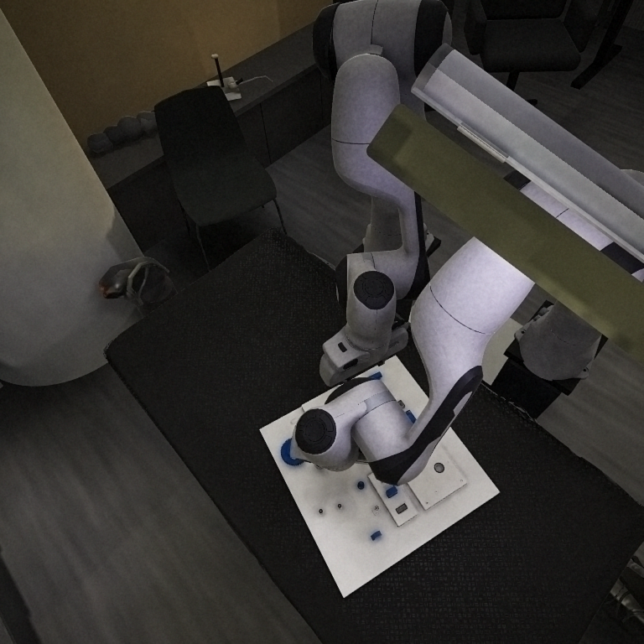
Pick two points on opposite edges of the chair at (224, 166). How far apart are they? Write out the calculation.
Real span: about 41.0 cm
Opposite edges: (175, 190), (252, 154)
Span in pixels = sqrt((252 - 175)^2 + (190 - 154)^2) = 85 px
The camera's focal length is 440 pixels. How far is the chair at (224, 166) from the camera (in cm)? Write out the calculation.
Distance from the camera = focal length * real span / span in pixels = 440 * 41.0 / 85 = 212.2 cm
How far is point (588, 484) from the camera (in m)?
0.932
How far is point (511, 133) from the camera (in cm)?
30.3
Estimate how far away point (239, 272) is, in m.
1.302
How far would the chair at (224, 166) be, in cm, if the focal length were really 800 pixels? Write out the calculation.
Distance from the camera = focal length * real span / span in pixels = 800 * 41.0 / 85 = 385.9 cm
